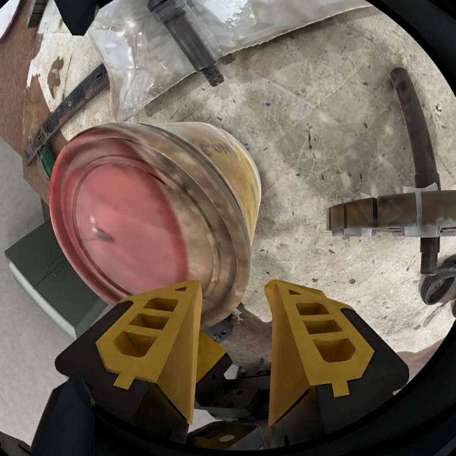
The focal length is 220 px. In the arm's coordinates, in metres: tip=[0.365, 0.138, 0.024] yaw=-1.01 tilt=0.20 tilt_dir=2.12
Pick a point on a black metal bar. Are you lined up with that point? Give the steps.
Black metal bar: at (92, 83)
Spot straight below the gripper: (243, 271)
Error right in the picture ≈ -0.197 m
Error up in the picture ≈ 0.127 m
Picture right, in the arm's axes = (cos(yaw), sin(yaw)) = (cos(-1.01), sin(-1.01)) = (0.532, -0.847)
Picture up, in the arm's axes = (-sin(yaw), cos(yaw)) = (0.847, 0.532)
Move = error right × picture right + error up × picture up = -0.197 × (0.532, -0.847) + 0.127 × (0.847, 0.532) = (0.003, 0.234) m
Target = tip + move = (0.365, 0.138) + (0.003, 0.234) = (0.368, 0.372) m
Distance to move = √(0.003² + 0.234²) = 0.234 m
Lined up (within 0.02 m)? 0.234 ≥ 0.02, so no
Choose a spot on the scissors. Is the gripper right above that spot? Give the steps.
Scissors: at (431, 299)
Spot straight below the gripper: (243, 271)
Error right in the picture ≈ 0.245 m
Error up in the picture ≈ -0.102 m
Picture right, in the arm's axes = (cos(yaw), sin(yaw)) = (cos(-1.01), sin(-1.01)) = (0.532, -0.847)
Picture up, in the arm's axes = (-sin(yaw), cos(yaw)) = (0.847, 0.532)
Move = error right × picture right + error up × picture up = 0.245 × (0.532, -0.847) + (-0.102) × (0.847, 0.532) = (0.044, -0.262) m
Target = tip + move = (0.365, 0.138) + (0.044, -0.262) = (0.409, -0.124) m
Distance to move = √(0.044² + (-0.262)²) = 0.266 m
Lined up (within 0.02 m)? 0.266 ≥ 0.02, so no
